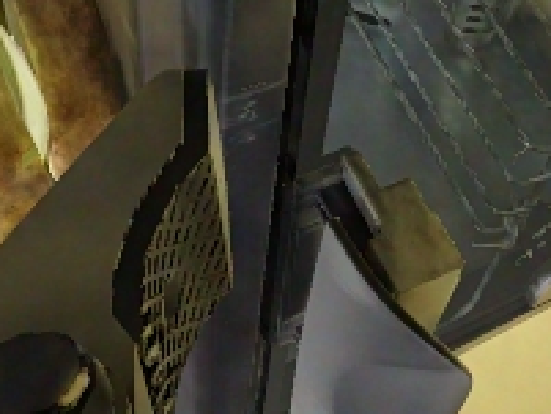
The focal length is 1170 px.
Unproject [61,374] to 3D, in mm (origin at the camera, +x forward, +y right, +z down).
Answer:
(87, -15, 12)

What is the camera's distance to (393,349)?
7.95 inches

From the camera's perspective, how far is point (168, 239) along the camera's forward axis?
0.112 metres

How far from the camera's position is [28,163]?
217 millimetres

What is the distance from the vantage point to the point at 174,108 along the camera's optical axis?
0.387 feet

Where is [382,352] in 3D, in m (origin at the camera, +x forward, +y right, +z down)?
(0.206, 0.019, 0.025)

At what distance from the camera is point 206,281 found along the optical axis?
0.123m

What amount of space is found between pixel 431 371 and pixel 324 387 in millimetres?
44

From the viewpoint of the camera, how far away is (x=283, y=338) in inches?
11.15

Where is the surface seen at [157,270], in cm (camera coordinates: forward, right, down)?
(11.0, -1.0, 0.6)

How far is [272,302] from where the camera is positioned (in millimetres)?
262

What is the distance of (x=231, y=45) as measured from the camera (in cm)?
15.2

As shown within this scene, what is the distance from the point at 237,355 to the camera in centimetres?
27.1
